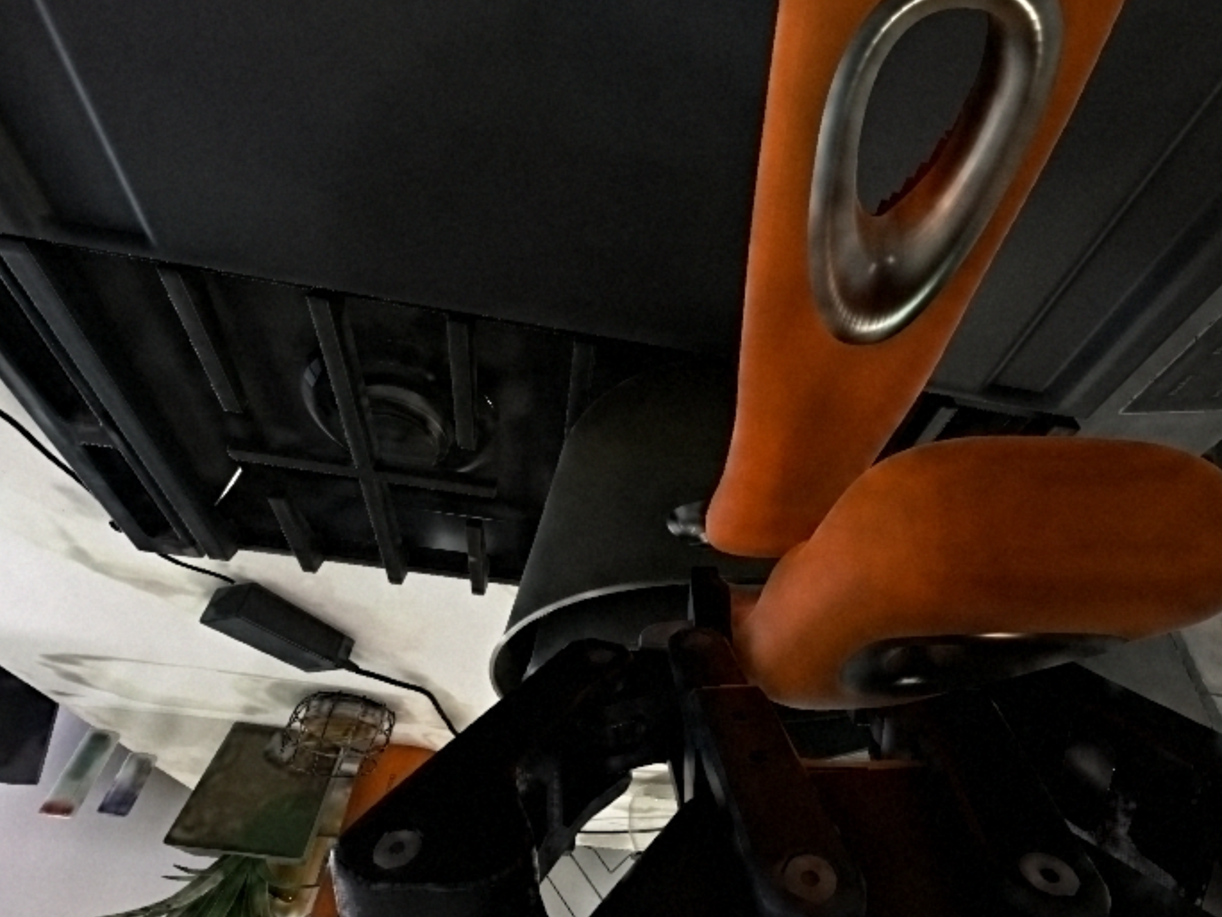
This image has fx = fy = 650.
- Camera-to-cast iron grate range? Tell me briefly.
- 32.3 centimeters or so.
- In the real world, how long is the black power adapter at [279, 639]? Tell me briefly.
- Approximately 13.2 centimeters.
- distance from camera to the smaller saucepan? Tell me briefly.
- Roughly 4.3 centimeters.
